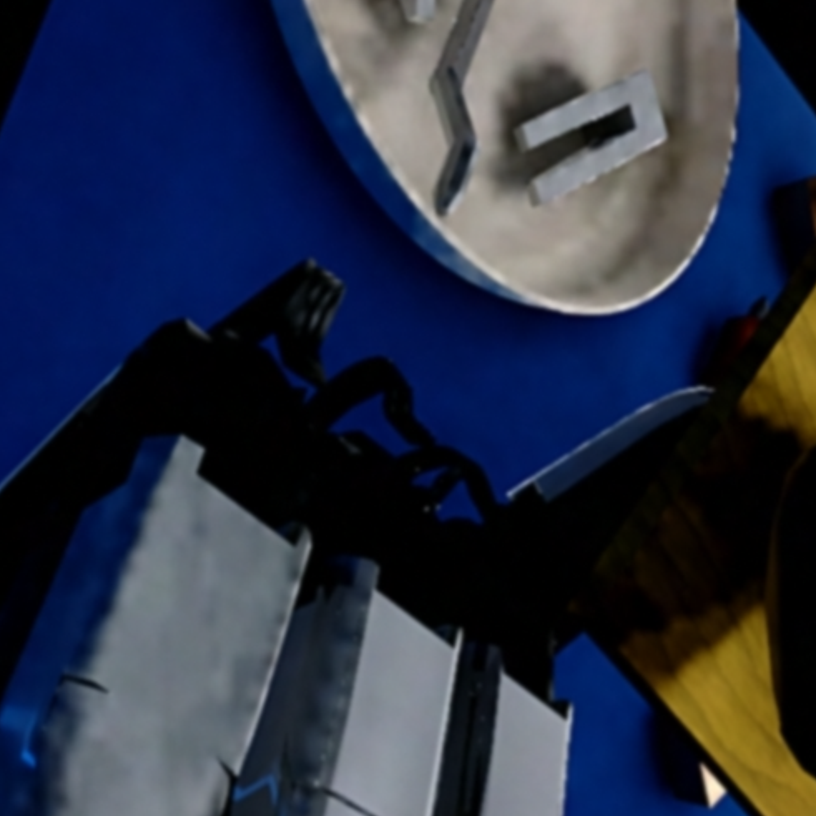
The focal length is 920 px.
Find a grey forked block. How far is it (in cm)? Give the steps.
Location: (619, 125)
Edge pixels: (572, 101), (606, 170)
Size in pixels = sqrt((606 - 572)**2 + (170 - 101)**2) = 77 px
Real size ~ 2.2 cm
Depth = focal length * real size / size in pixels = 920 * 2.2 / 77 = 26.3 cm
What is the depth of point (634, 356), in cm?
31.6
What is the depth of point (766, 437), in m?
0.107
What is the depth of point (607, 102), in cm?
27.0
